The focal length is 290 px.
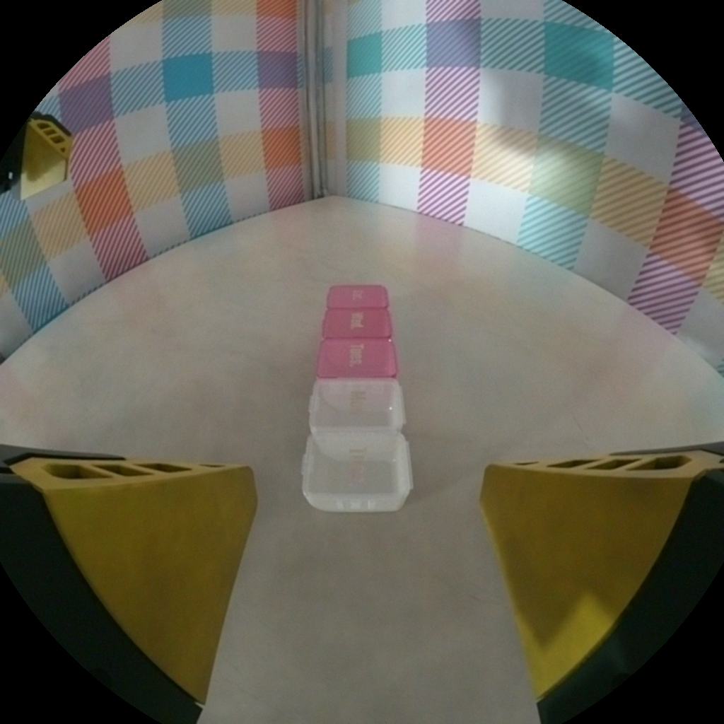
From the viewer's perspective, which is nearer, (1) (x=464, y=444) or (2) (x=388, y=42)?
(1) (x=464, y=444)

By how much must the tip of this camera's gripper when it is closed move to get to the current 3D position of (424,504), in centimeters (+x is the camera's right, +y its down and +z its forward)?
(2.5, 2.6, 3.8)

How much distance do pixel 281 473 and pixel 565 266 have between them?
39.7 cm

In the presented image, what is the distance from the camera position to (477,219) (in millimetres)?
359

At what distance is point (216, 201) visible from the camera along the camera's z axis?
1.373 ft

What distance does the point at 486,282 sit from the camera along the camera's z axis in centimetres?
24.7

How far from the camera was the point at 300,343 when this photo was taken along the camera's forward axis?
0.606 feet

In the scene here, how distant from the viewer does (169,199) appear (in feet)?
1.152

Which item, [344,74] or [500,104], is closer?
[500,104]

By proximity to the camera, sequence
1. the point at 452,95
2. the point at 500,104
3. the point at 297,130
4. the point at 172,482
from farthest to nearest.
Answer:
the point at 297,130, the point at 452,95, the point at 500,104, the point at 172,482

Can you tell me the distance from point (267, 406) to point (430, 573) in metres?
0.115

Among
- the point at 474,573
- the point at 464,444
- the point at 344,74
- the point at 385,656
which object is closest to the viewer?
the point at 385,656

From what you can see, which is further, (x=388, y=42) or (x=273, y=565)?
(x=388, y=42)

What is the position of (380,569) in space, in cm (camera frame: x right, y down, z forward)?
(0.7, 8.1, 9.1)

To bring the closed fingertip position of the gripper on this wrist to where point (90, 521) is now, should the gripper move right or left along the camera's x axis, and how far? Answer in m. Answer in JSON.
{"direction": "left", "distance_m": 0.033}

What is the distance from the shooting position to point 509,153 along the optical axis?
0.267 m

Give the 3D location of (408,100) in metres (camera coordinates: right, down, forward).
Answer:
(0.072, -0.407, 0.306)

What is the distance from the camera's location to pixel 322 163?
0.493 metres

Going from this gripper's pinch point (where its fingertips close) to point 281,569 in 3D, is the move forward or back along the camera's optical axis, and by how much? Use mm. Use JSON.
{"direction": "forward", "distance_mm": 17}

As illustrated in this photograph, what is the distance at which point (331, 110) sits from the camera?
0.404 m

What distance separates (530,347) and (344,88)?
0.547 m

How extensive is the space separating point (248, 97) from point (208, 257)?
34.6 cm

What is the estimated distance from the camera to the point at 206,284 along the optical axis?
25.2cm

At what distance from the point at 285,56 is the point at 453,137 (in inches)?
14.97

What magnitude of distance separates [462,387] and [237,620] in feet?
0.531

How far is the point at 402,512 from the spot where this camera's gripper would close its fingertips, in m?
0.049

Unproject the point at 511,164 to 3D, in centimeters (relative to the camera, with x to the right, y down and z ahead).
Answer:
(19.6, -26.0, 27.5)
